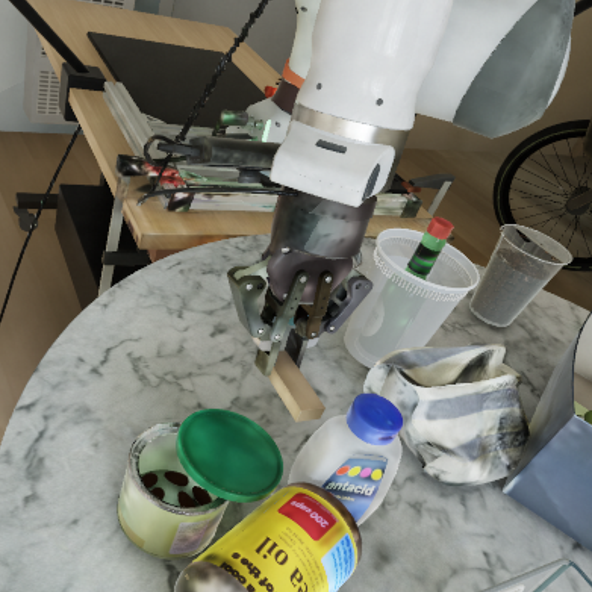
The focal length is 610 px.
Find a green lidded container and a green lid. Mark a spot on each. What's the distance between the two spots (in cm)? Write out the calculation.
Green lidded container: at (199, 523), depth ≈ 44.3 cm
Green lid: at (236, 448), depth ≈ 48.1 cm
Difference across the image ≈ 5.5 cm
Depth difference = 48.1 - 44.3 = 3.8 cm
Straight-line distance = √(difference across the image² + depth difference²) = √(5.5² + 3.8²) = 6.7 cm
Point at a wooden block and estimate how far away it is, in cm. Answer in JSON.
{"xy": [305, 398], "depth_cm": 51.9}
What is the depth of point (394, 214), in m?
1.142
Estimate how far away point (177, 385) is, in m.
0.618
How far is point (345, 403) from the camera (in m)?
0.660
